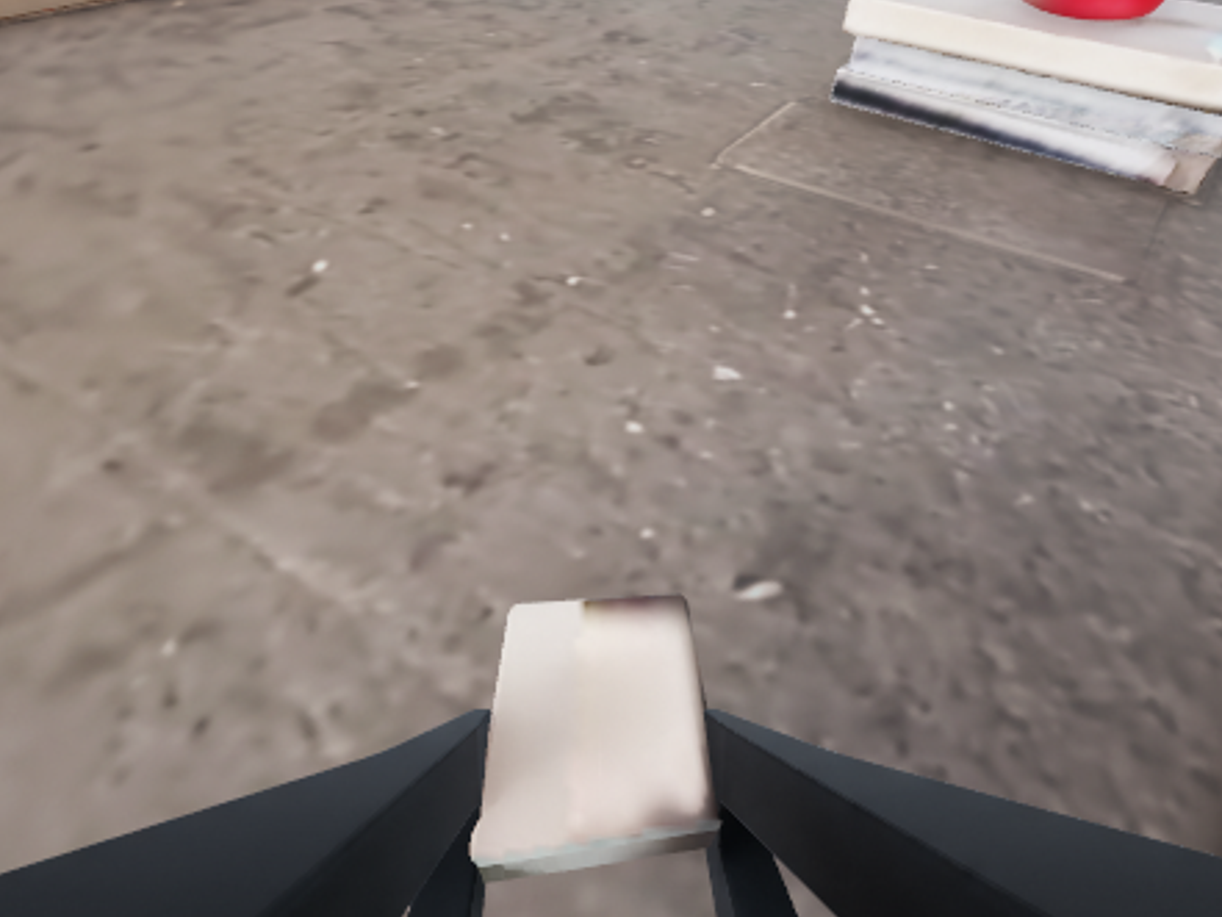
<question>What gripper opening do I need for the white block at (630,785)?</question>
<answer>About 3.0 centimetres.</answer>
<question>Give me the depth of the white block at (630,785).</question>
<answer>Roughly 9.5 centimetres.</answer>
